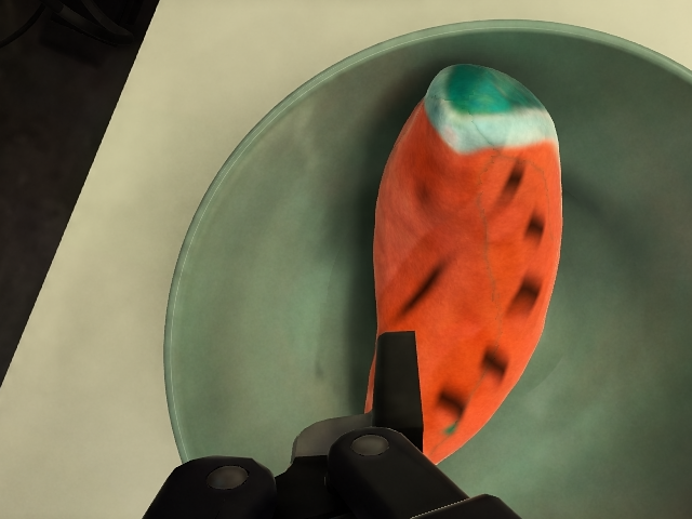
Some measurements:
distance gripper fingertips→the toy watermelon slice located at (477, 130)? Measure in millimetres. Reply in plain English. The distance separating the toy watermelon slice located at (477, 130) from the fingertips is 58 millimeters.
How far do I shift left or right to line up with the spot at pixel (88, 217)? Measure in millimetres. Reply in plain English. Taken left-right from the claw, the spot at pixel (88, 217) is located 137 millimeters left.
Is it the spot at pixel (145, 52) or the spot at pixel (421, 354) that's closer to the gripper fingers? Reply in plain English. When the spot at pixel (145, 52) and the spot at pixel (421, 354) are compared by distance to the fingertips, the closer is the spot at pixel (421, 354).
Would the gripper still be short of the spot at pixel (88, 217) after advancing 200 millimeters in the direction it points? No.
